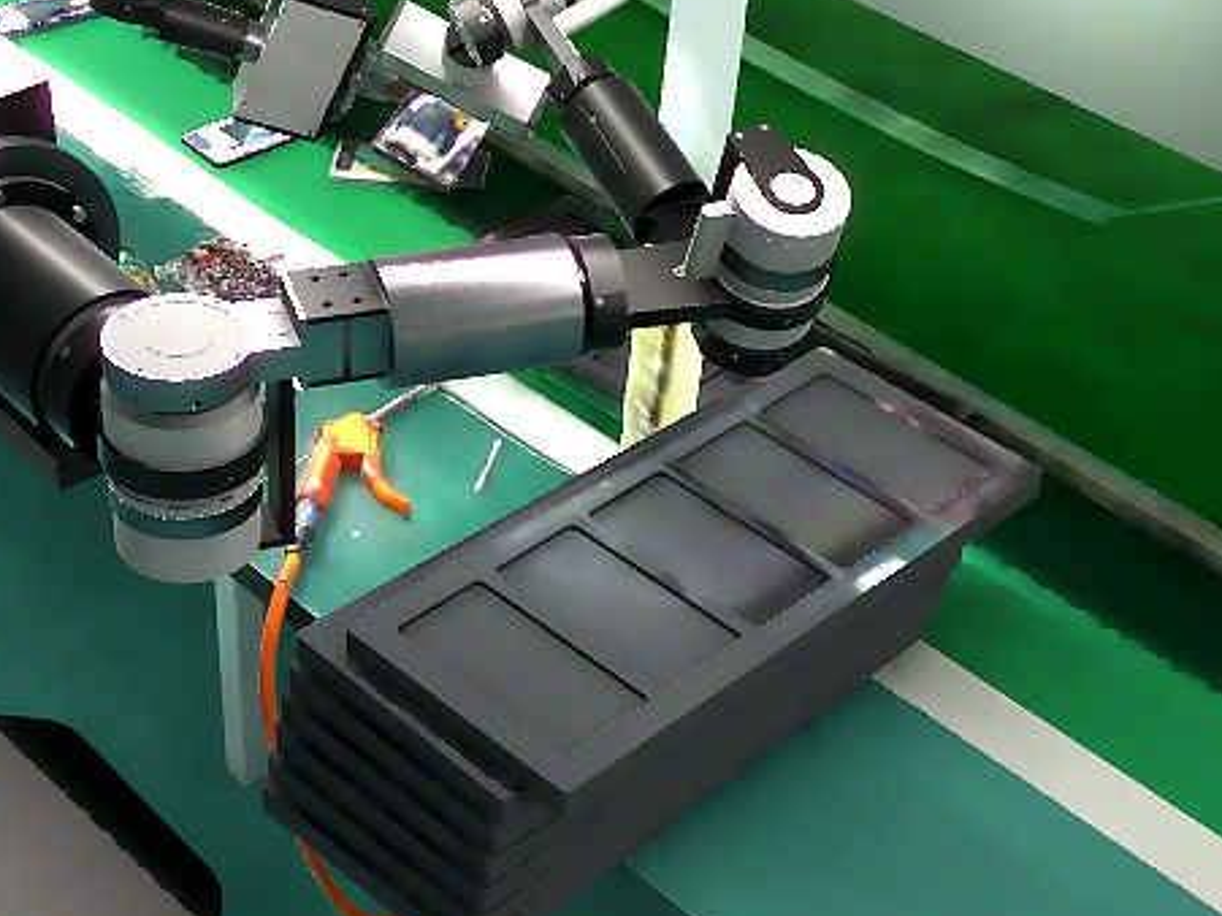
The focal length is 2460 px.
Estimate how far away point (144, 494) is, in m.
1.56
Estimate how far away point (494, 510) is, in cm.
215.1
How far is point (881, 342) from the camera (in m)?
2.36
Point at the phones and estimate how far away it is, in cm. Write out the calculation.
Pixel: (448, 139)
Edges: (392, 116), (469, 159)
Apparent span = sqrt((469 - 392)^2 + (159 - 116)^2) = 88 px
Physical span: about 7.9 cm
Depth = focal length * physical span / apparent span = 2460 * 7.9 / 88 = 220.8 cm
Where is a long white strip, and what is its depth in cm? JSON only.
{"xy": [1125, 803], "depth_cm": 187.6}
